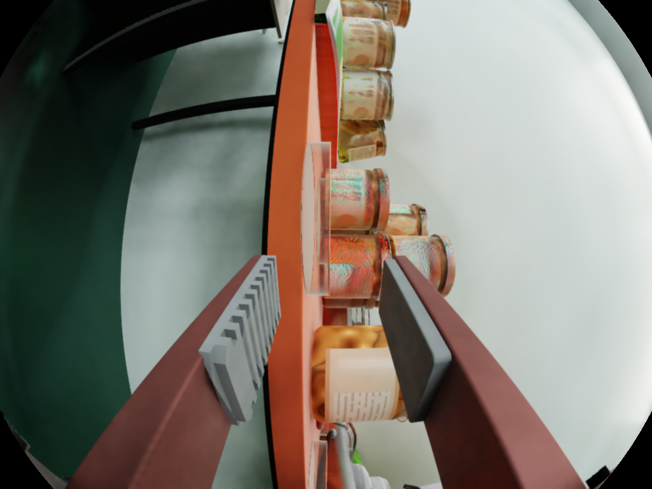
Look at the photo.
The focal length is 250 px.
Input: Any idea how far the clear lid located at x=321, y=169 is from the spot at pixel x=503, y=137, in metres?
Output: 0.984 m
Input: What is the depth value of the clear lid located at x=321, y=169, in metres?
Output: 0.104 m
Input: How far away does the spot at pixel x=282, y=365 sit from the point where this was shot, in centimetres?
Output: 11.5 cm
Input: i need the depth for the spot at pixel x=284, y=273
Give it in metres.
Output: 0.120 m
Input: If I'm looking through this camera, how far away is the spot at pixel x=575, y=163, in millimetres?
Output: 715 mm
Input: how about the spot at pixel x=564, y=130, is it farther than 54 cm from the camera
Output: Yes
